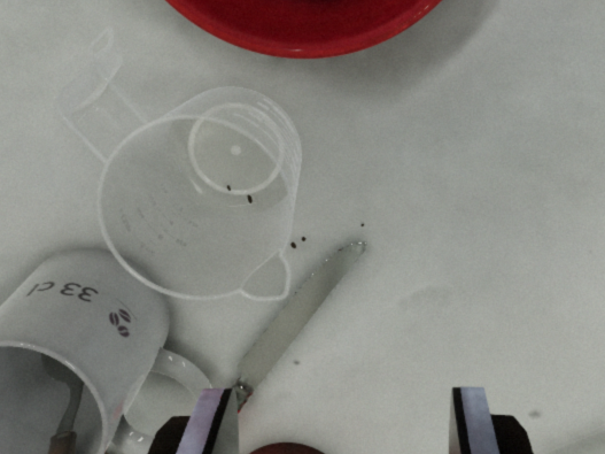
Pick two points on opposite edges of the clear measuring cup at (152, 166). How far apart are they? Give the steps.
True size ~ 10.3 cm
Endpoints: (72, 130), (292, 229)
Size in the image = sqrt((292 - 72)**2 + (229 - 130)**2) = 241 px
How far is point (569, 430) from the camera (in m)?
0.44
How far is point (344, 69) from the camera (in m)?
0.39
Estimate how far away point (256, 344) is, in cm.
42.4
